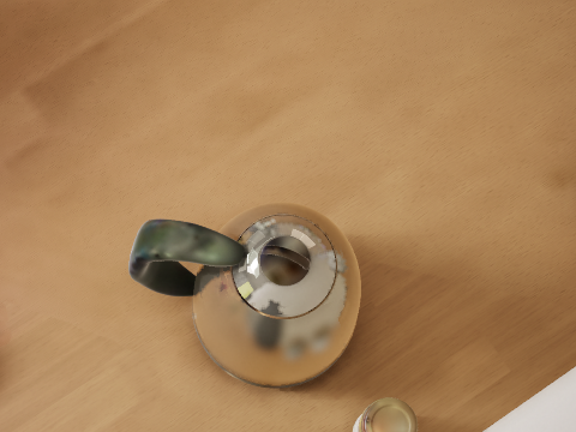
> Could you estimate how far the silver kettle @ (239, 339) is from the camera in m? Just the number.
1.41
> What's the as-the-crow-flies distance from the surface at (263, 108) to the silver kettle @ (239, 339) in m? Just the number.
0.29
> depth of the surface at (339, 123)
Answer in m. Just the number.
1.61
